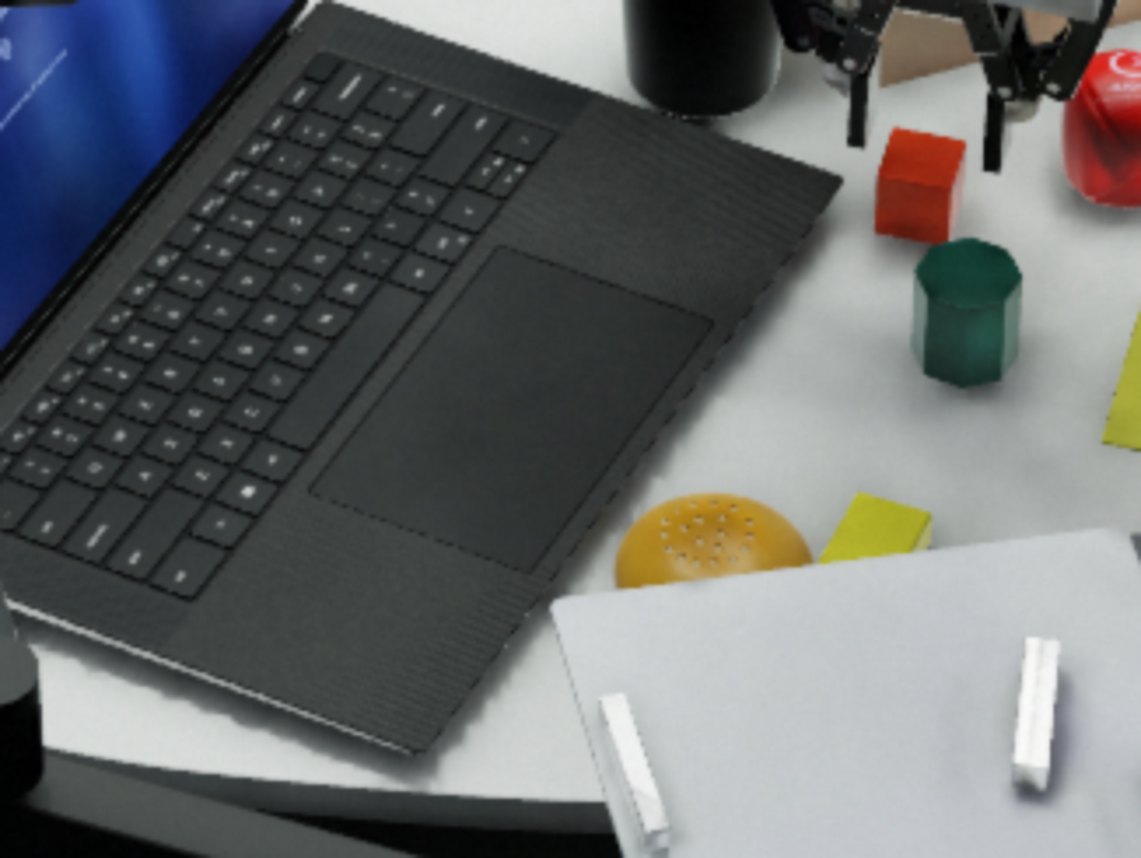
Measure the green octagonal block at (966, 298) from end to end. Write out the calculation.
Actual size ~ 5.6 cm
Endpoints: (966, 238), (966, 388)
Size in pixels = 388 - 238 = 150 px
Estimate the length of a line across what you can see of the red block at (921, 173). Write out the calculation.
Actual size ~ 4.0 cm
Endpoints: (910, 239), (929, 133)
Size in pixels = sqrt((929 - 910)**2 + (239 - 133)**2) = 108 px
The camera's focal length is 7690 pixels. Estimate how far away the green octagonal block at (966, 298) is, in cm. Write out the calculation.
Distance from the camera = focal length * actual size / size in pixels = 7690 * 5.6 / 150 = 287.1 cm
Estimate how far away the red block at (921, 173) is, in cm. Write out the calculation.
Distance from the camera = focal length * actual size / size in pixels = 7690 * 4.0 / 108 = 284.8 cm
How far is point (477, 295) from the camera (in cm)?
286.8
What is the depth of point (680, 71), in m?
2.94
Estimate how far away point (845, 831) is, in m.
2.48
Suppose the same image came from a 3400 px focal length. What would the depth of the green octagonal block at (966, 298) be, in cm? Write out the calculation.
Distance from the camera = focal length * actual size / size in pixels = 3400 * 5.6 / 150 = 126.9 cm
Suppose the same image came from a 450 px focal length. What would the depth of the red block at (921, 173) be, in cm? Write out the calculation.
Distance from the camera = focal length * actual size / size in pixels = 450 * 4.0 / 108 = 16.7 cm
